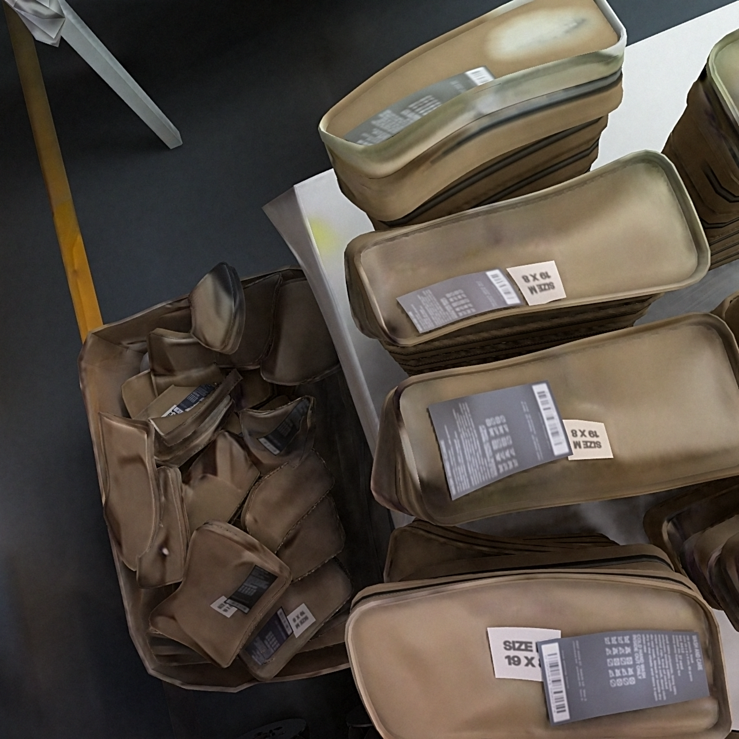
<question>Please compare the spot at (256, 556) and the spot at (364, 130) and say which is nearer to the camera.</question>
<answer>spot at (364, 130)</answer>
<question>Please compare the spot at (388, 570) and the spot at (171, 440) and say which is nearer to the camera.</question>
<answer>spot at (388, 570)</answer>
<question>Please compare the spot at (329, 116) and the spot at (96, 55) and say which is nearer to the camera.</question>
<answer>spot at (329, 116)</answer>
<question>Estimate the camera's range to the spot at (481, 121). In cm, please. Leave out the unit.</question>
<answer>41.8</answer>
